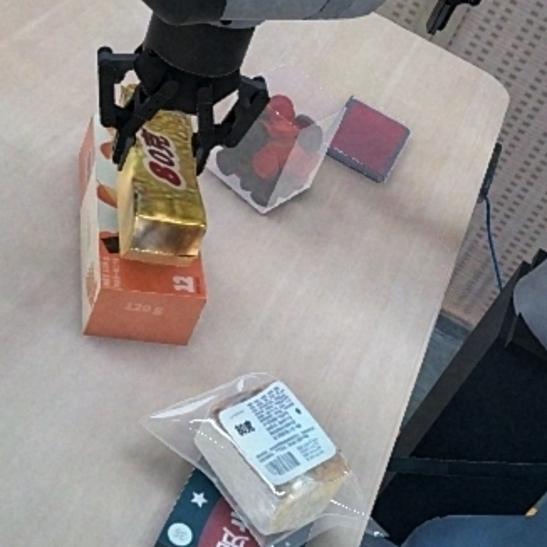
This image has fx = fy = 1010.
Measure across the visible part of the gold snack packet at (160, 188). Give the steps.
True size ≈ 6.8 cm
Edge pixels: (117, 191), (199, 186)
Size in the image = √((199 - 117)² + (191 - 186)²) = 82 px
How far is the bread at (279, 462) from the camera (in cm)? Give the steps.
True size ≈ 8.2 cm
Edge pixels: (233, 506), (318, 426)
Size in the image = √((318 - 233)² + (506 - 426)²) = 117 px
Distance = focal length · true size / size in the image = 1010 · 8.2 / 117 = 70.8 cm
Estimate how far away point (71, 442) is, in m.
0.721
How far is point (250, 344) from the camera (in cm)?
85.7
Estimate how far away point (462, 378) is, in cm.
106.0
